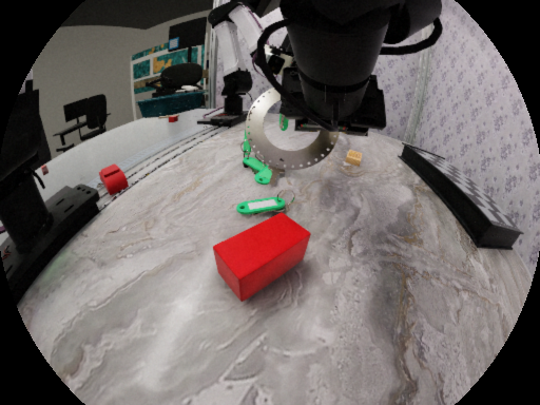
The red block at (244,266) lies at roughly 10 cm from the camera.
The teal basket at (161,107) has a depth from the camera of 65 cm.
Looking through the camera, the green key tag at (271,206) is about 19 cm away.
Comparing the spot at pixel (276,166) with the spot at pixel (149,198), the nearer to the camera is the spot at pixel (149,198).
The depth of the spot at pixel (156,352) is 7 cm.
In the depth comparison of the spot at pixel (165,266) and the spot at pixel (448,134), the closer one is the spot at pixel (165,266).
